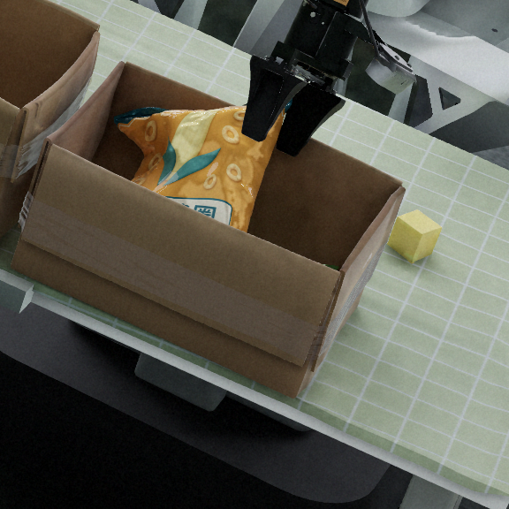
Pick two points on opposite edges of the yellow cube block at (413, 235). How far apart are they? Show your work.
Physical span ≈ 4.7 cm
Edges: (400, 254), (427, 217)
Span in pixels = sqrt((427 - 400)^2 + (254 - 217)^2) = 46 px
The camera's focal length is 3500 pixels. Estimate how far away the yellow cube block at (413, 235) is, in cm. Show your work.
Distance from the camera = focal length * physical span / span in pixels = 3500 * 4.7 / 46 = 357.6 cm
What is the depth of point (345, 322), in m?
3.413
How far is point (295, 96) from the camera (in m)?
3.363
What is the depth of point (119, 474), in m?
4.208
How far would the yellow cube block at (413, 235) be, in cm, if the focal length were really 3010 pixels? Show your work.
Distance from the camera = focal length * physical span / span in pixels = 3010 * 4.7 / 46 = 307.5 cm
